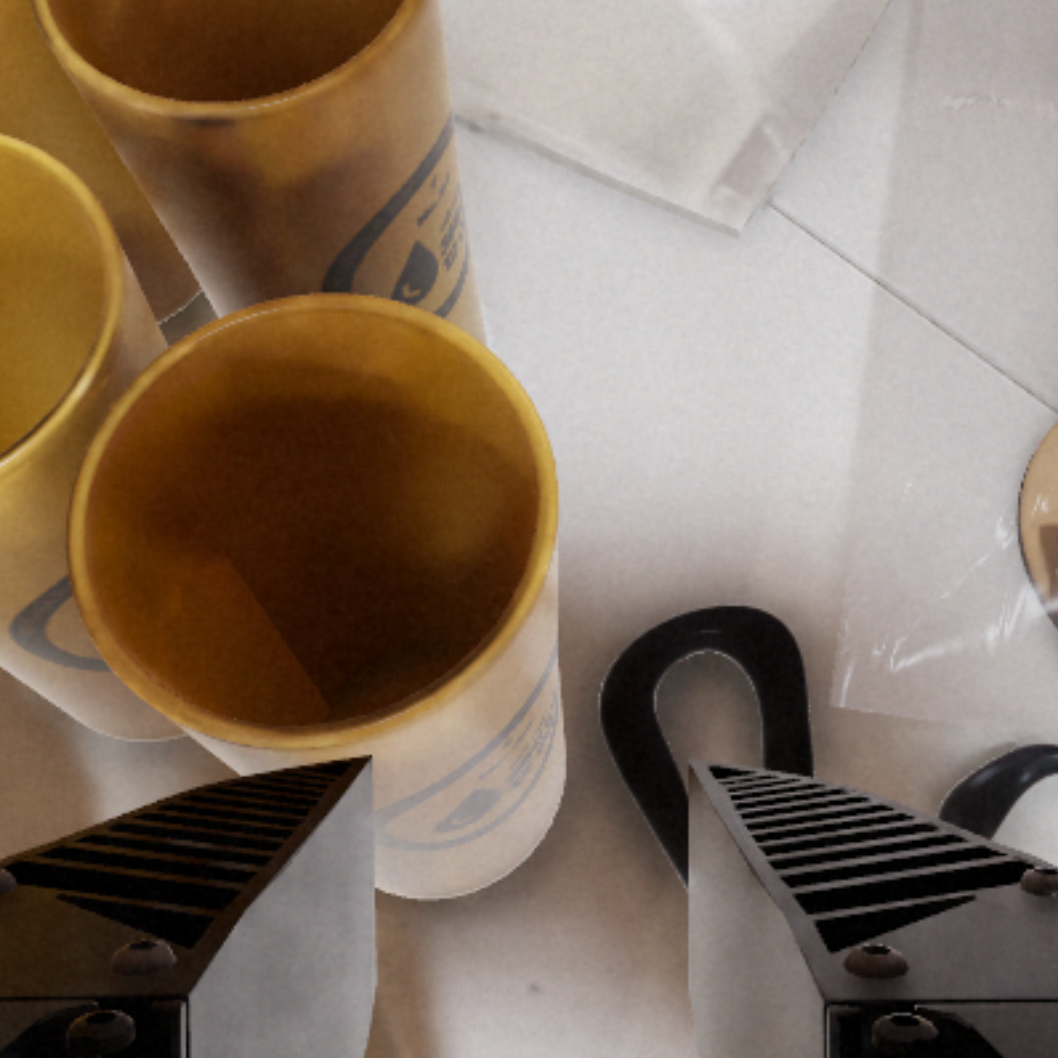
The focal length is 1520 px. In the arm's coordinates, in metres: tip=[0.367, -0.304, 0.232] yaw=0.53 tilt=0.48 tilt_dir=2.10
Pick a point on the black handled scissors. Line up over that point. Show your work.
Black handled scissors: pixel (652, 769)
Spot straight below the gripper: (552, 1041)
Gap right in the image ≈ 0.021 m
Gap up in the image ≈ 0.051 m
Image right, in the arm's axes = (cos(yaw), sin(yaw)) = (cos(0.53), sin(0.53)) = (0.863, 0.506)
Image up, in the arm's axes = (-sin(yaw), cos(yaw)) = (-0.506, 0.863)
Move = gap right × image right + gap up × image up = 0.021 × (0.863, 0.506) + 0.051 × (-0.506, 0.863) = (-0.008, 0.055) m
Goal = tip + move = (0.367, -0.304) + (-0.008, 0.055) = (0.359, -0.249) m
Distance to move = √((-0.008)² + 0.055²) = 0.056 m
Lined up before the move (within 0.02 m)? 0.056 ≥ 0.02, so no
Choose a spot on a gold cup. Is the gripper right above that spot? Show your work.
Gold cup: pixel (378, 578)
Spot straight below the gripper: (552, 1041)
Gap right in the image ≈ -0.034 m
Gap up in the image ≈ 0.081 m
Image right, in the arm's axes = (cos(yaw), sin(yaw)) = (cos(0.53), sin(0.53)) = (0.863, 0.506)
Image up, in the arm's axes = (-sin(yaw), cos(yaw)) = (-0.506, 0.863)
Move = gap right × image right + gap up × image up = -0.034 × (0.863, 0.506) + 0.081 × (-0.506, 0.863) = (-0.070, 0.053) m
Goal = tip + move = (0.367, -0.304) + (-0.070, 0.053) = (0.297, -0.251) m
Distance to move = √((-0.070)² + 0.053²) = 0.088 m
Lined up (within 0.02 m)? 0.088 ≥ 0.02, so no
